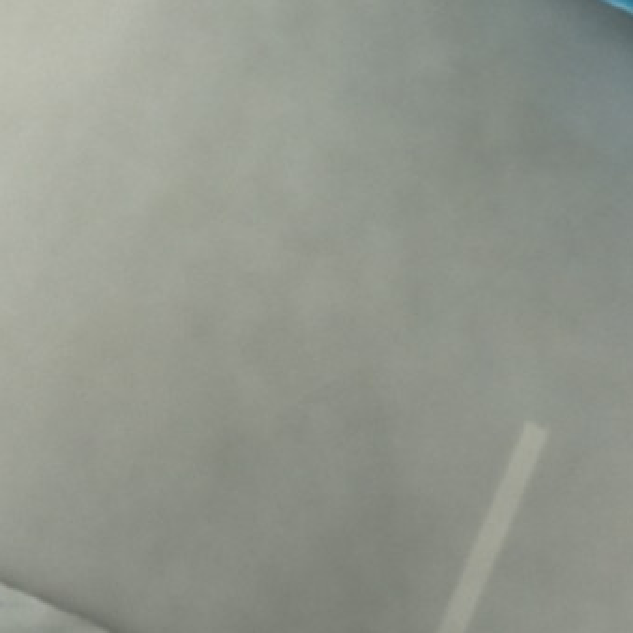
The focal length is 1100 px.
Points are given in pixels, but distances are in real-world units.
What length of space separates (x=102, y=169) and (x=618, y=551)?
172 millimetres

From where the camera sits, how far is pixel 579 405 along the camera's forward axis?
0.905 ft

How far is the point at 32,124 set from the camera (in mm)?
319

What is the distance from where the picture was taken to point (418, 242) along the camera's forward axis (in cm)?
29.0

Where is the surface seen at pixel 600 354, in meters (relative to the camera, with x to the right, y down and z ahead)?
(0.072, 0.010, 0.276)

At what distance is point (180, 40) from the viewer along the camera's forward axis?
0.311 meters

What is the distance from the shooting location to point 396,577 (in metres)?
0.283

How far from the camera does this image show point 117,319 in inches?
12.09

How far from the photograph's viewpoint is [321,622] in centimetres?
28.6

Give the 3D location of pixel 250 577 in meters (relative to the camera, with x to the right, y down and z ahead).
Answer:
(-0.016, 0.066, 0.292)

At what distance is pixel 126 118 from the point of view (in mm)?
313

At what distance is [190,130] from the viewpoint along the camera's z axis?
308mm

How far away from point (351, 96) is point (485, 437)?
0.099m

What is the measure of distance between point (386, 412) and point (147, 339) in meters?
0.069

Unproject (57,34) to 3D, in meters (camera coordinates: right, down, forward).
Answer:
(-0.075, -0.082, 0.321)
